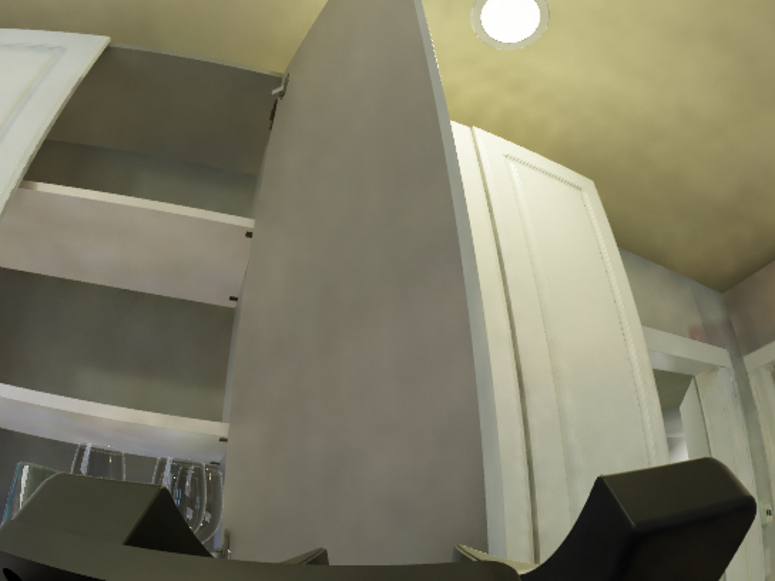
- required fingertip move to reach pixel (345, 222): left 1 inch, up 3 inches and forward 9 inches
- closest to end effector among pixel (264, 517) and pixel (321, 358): pixel (321, 358)
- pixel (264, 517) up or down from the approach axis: down
